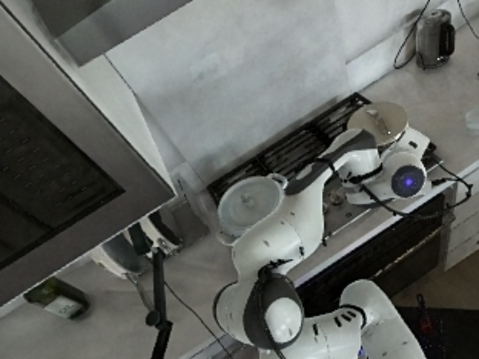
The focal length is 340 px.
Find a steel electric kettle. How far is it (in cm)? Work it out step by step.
Location: (430, 40)
Edges: (416, 37), (454, 37)
Apparent size = 454 - 416 = 38 px
Physical size: about 14.8 cm
Depth = focal length * physical size / apparent size = 340 * 14.8 / 38 = 132.4 cm
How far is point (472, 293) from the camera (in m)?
1.810
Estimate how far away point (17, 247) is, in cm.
64.8
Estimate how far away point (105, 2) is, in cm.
53.4
